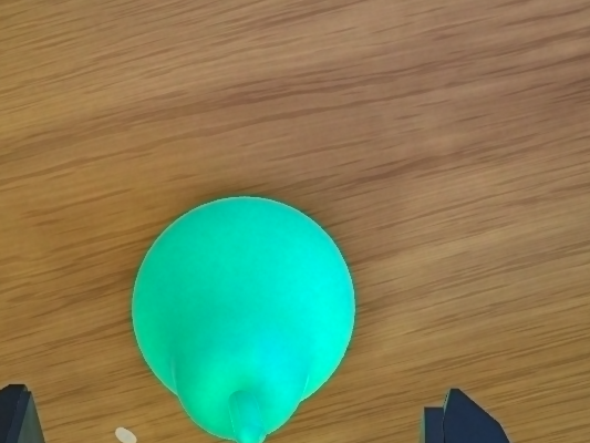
Which of these is closer to the viewer: the surface at (65, 215) or the green pear near (233, 335)?
The green pear near (233, 335)
Checking: how far is the surface at (49, 243) from my camera right now (cm)? Roughly is fine.
18 centimetres
Let me know the depth of the surface at (344, 395). [cm] Roughly is fine.
19 centimetres
please estimate depth for the surface at (307, 359)
[cm] Roughly is fine.
14 centimetres
How far away from the viewer does the surface at (268, 185) sit (cm)? Roughly is fine.
17 centimetres
Range to the surface at (218, 100) (cm)? Roughly is fine.
17 centimetres
Is the surface at (494, 281) less than 30 centimetres from the camera?
Yes
Please compute the straight-line distance between the surface at (268, 185) and the green pear near (233, 335). [cm] Roughly is fine.
5 centimetres
